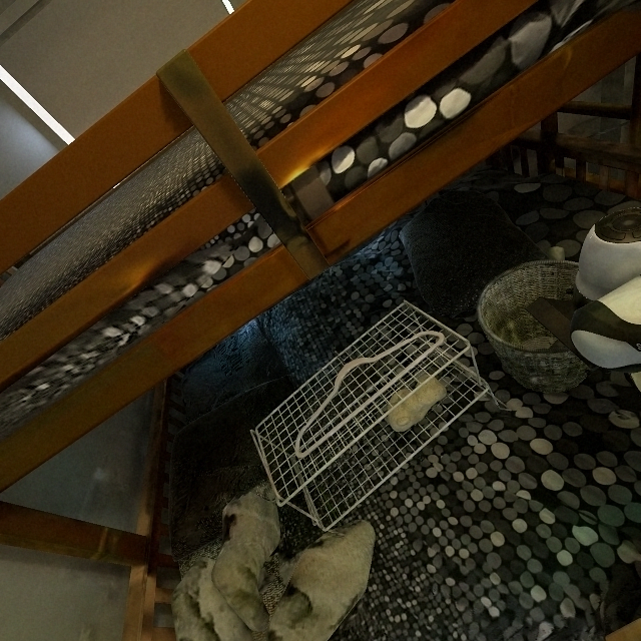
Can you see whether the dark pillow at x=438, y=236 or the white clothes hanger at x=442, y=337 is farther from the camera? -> dark pillow
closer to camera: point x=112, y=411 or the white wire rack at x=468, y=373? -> point x=112, y=411
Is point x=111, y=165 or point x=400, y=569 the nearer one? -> point x=111, y=165
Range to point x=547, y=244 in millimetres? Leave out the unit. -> 1195
